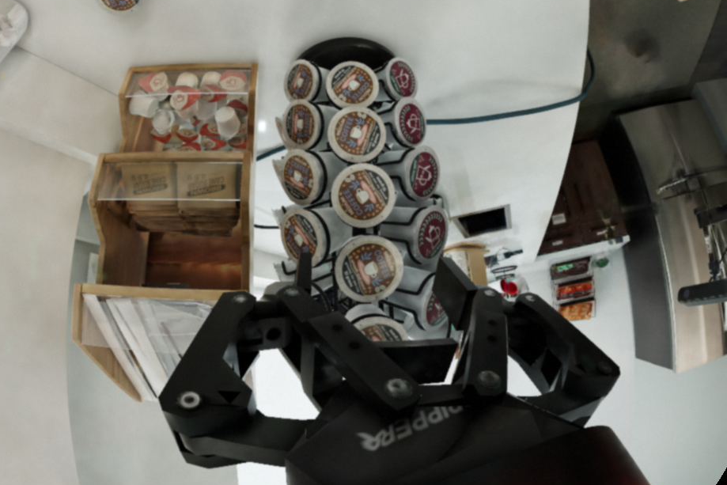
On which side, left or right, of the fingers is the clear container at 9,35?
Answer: left
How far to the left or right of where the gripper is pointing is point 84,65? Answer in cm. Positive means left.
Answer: 32.6
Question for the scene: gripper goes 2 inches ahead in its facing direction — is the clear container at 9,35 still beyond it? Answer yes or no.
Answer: Yes
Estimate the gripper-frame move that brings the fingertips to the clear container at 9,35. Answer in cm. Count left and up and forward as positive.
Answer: 35.1, 20.5, 9.4
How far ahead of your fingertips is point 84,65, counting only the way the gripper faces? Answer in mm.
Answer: 208
